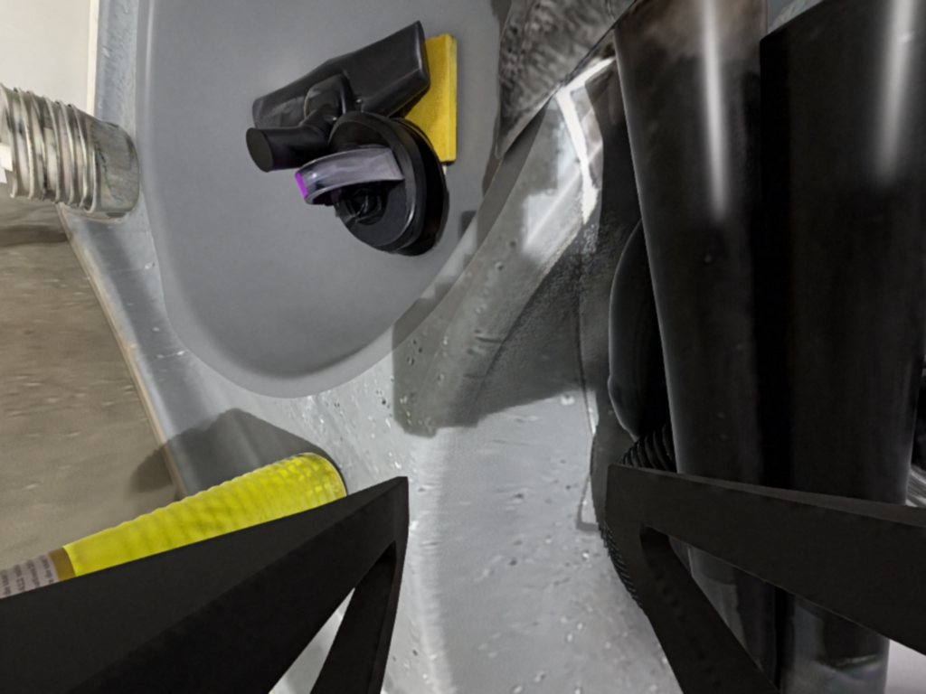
Q1. how far forward along the approach axis is the black vacuum cleaner component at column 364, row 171 relative to the finger tips
Roughly is fine.
A1. 24 centimeters.

Q2. how far forward along the approach axis is the black vacuum floor nozzle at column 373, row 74 relative to the finger tips
Roughly is fine.
A2. 31 centimeters.

Q3. how far forward along the approach axis is the dark grey cloth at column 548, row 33 relative to the finger tips
Roughly is fine.
A3. 6 centimeters.

Q4. how far forward along the approach axis is the surface at column 404, row 58 relative to the finger tips
Roughly is fine.
A4. 30 centimeters.

Q5. how far forward along the approach axis is the surface at column 595, row 407 relative to the finger tips
Roughly is fine.
A5. 18 centimeters.

Q6. Report fingertip-to-black vacuum tube at pixel column 687, row 175 range. Roughly is fine.
A6. 10 centimeters.

Q7. Is the surface at column 404, row 58 to your left, gripper-wise?
A7. Yes.

